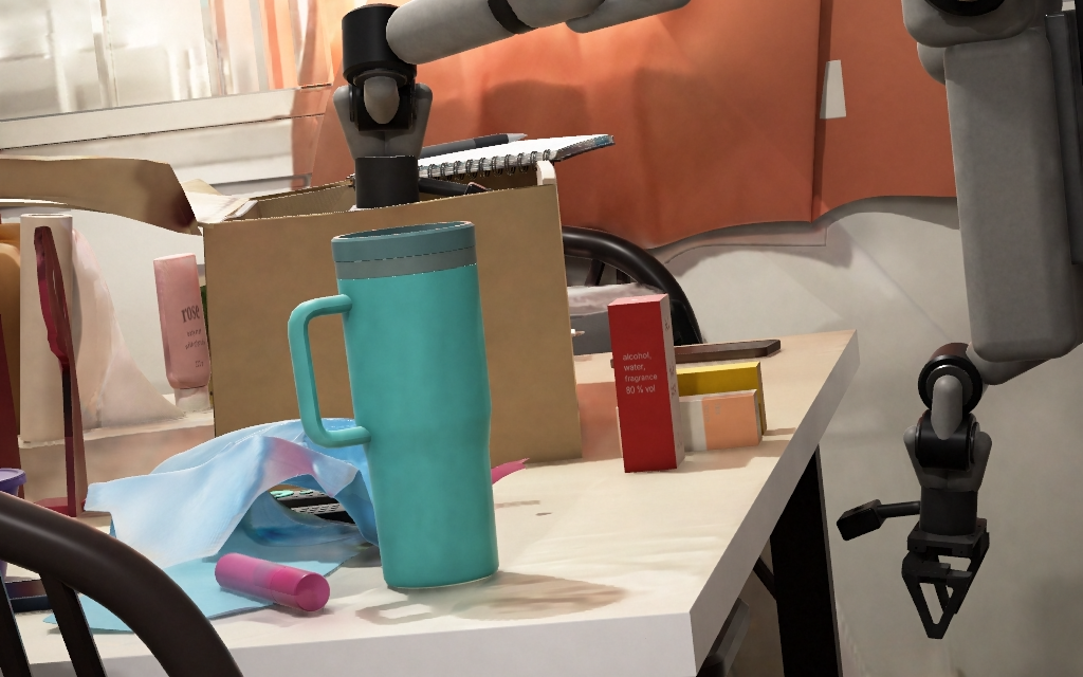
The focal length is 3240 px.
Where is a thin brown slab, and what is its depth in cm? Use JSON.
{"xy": [702, 355], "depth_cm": 338.6}
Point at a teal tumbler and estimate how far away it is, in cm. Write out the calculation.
Pixel: (409, 340)
Edge pixels: (376, 229), (410, 589)
Size in the image = sqrt((410 - 376)**2 + (589 - 229)**2) = 362 px
Actual size ~ 24.0 cm
Depth = focal length * actual size / size in the image = 3240 * 24.0 / 362 = 214.8 cm
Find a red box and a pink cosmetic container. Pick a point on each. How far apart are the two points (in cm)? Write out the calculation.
Red box: at (634, 351), depth ~ 258.5 cm
Pink cosmetic container: at (193, 369), depth ~ 345.7 cm
Difference across the image ~ 44.7 cm
Depth difference = 345.7 - 258.5 = 87.2 cm
Straight-line distance = sqrt(difference across the image**2 + depth difference**2) = sqrt(44.7**2 + 87.2**2) = 98.0 cm
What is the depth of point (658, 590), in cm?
203.8
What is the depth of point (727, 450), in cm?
267.4
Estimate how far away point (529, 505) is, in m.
2.48
